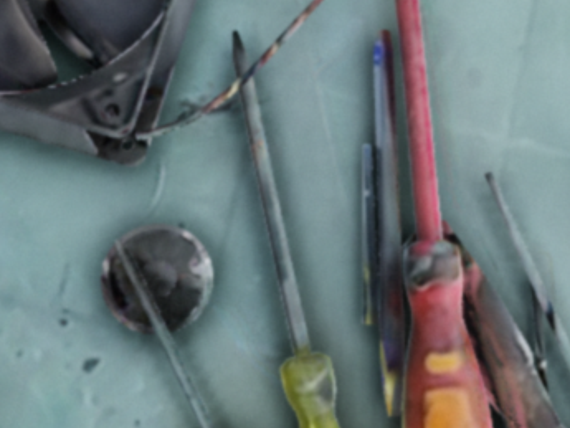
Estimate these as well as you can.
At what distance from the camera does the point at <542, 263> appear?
232 millimetres

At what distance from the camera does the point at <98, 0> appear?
203 millimetres

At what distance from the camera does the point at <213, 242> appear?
219 millimetres

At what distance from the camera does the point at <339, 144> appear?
231 millimetres

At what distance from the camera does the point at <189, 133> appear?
225 millimetres

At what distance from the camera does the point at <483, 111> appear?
241 millimetres

